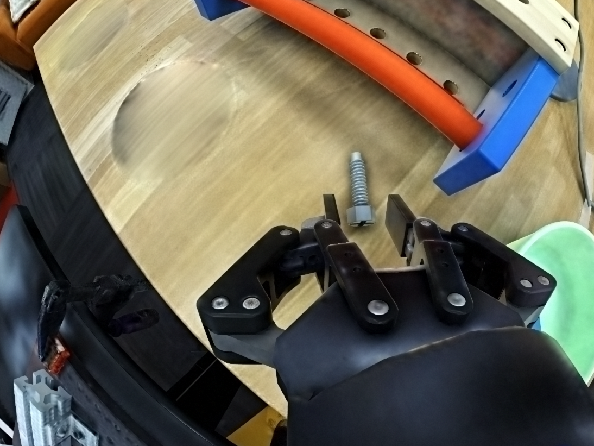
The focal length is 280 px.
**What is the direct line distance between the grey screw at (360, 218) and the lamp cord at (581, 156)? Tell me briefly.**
roughly 257 millimetres

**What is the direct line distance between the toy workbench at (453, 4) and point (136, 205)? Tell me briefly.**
roughly 304 millimetres

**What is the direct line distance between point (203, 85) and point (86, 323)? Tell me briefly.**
roughly 233 millimetres

